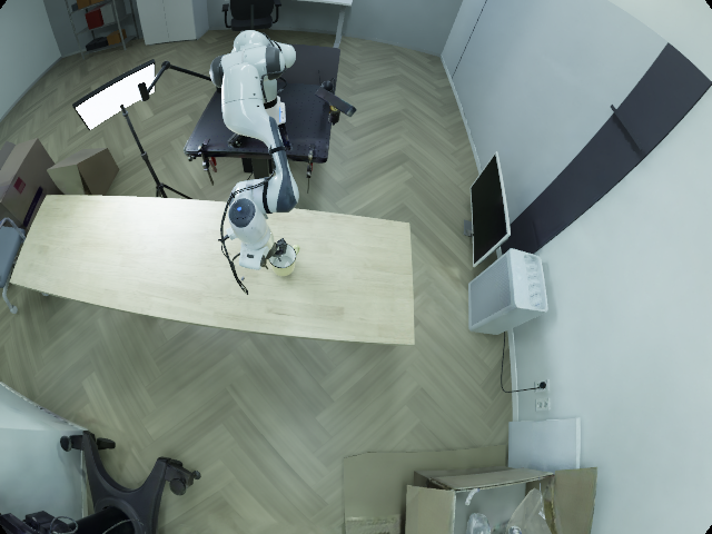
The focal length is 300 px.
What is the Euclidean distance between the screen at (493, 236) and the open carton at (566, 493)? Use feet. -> 4.9 ft
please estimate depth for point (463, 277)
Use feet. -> 6.6 ft
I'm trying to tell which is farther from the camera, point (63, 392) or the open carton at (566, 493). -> point (63, 392)
